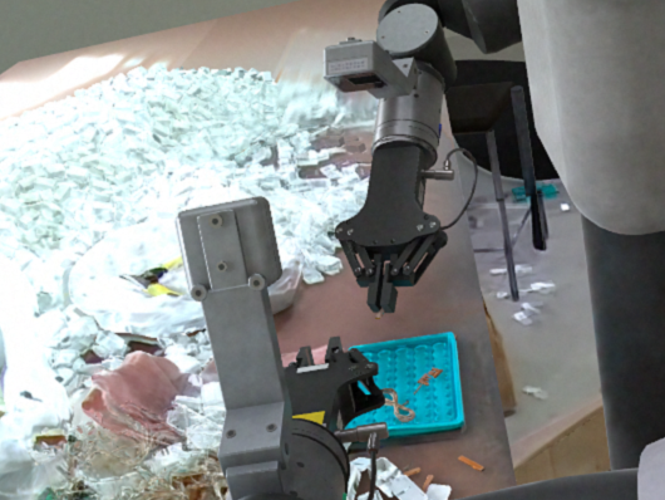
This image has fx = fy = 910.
Q1. In terms of distance to the camera, which is greater: point (336,74) or point (303,229)?
A1. point (303,229)

Q2. What's the camera depth reading for the open white case near (384,472)? Report lengths in cm. Just the number.
A2. 64.3

Q3. whats closer to the camera point (167,240) or point (512,4)
A3. point (512,4)

